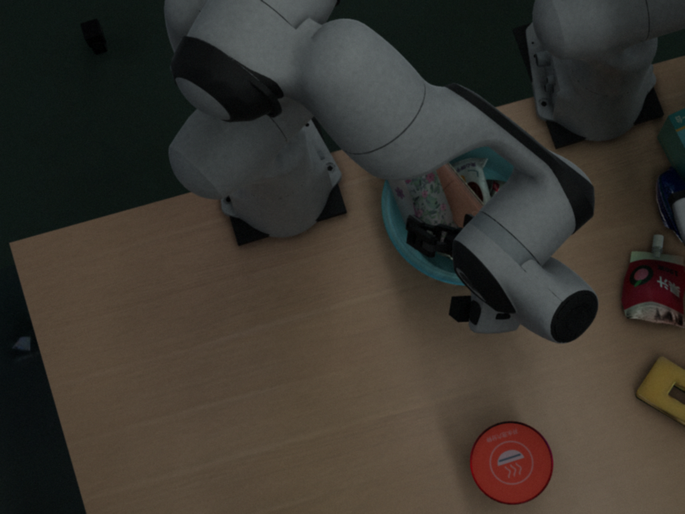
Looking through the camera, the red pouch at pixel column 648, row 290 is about 6.1 ft away.
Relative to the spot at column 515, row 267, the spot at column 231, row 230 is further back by 1.6 ft.
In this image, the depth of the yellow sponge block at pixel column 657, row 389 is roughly 6.0 ft.
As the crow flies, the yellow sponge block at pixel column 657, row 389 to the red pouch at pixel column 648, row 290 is 0.5 ft.
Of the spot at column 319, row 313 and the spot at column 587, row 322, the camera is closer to the spot at column 587, row 322.
